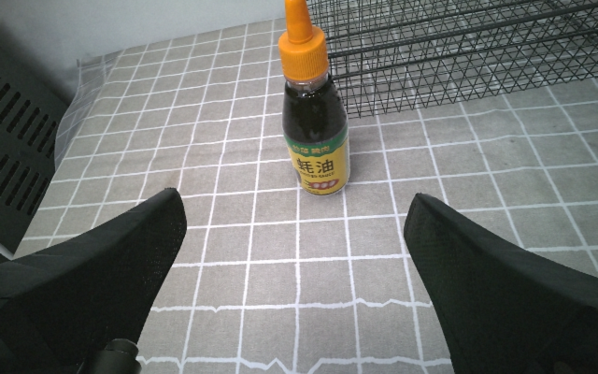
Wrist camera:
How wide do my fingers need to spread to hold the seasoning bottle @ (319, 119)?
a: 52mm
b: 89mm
a

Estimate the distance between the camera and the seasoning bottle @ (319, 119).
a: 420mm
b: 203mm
b

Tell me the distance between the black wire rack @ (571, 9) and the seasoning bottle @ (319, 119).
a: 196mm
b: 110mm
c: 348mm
a

